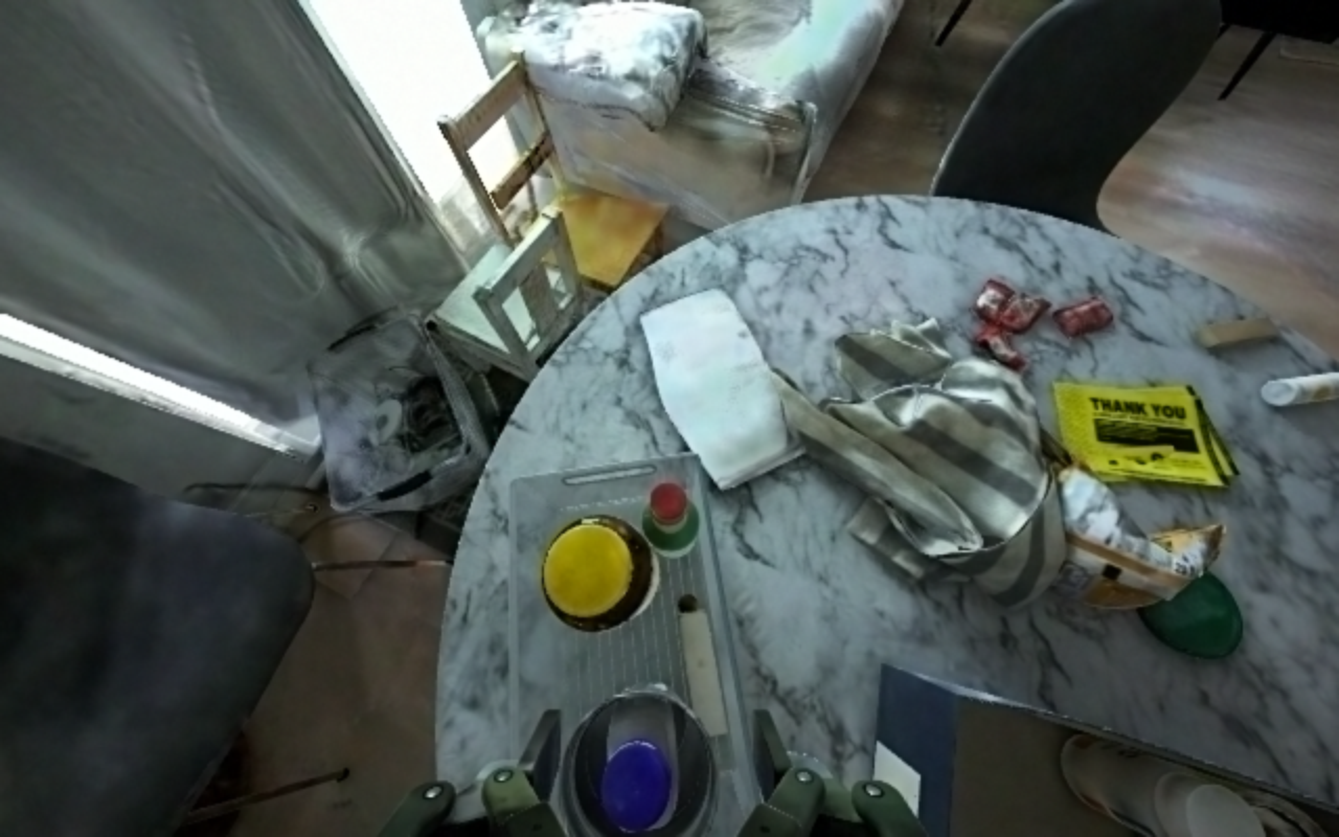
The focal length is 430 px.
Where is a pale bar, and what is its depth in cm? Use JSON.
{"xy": [697, 660], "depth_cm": 38.3}
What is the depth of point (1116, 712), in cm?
37.7
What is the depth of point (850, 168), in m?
1.647
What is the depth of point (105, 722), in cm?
64.7
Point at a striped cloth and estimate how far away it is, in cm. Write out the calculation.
Location: (952, 434)
Edges: (871, 331), (1010, 610)
Apparent size = sqrt((1010 - 871)^2 + (610 - 331)^2) = 312 px
Physical size ≈ 29.4 cm
Distance = focal length * physical size / apparent size = 430 * 29.4 / 312 = 40.5 cm
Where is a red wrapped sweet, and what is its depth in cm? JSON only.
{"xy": [990, 344], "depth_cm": 49.7}
